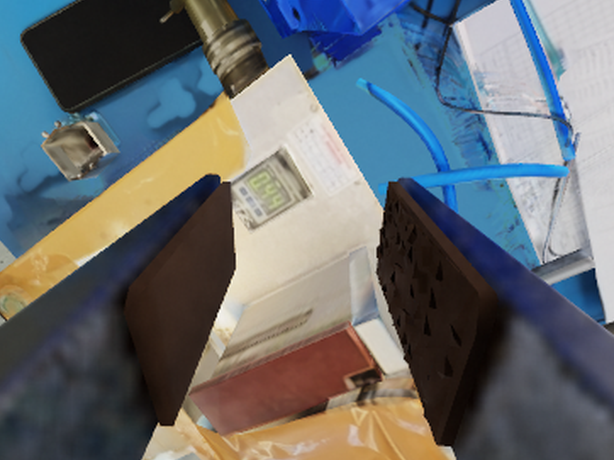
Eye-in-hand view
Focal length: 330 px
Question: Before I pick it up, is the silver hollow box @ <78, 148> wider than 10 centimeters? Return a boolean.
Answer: False

